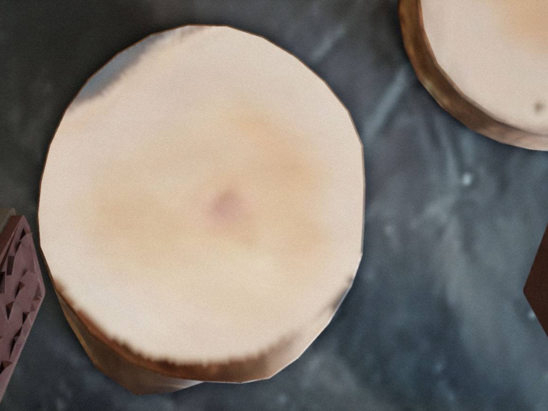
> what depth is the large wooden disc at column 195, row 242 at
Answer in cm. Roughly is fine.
approx. 14 centimetres
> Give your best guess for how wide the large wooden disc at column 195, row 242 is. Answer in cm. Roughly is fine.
approx. 8 centimetres
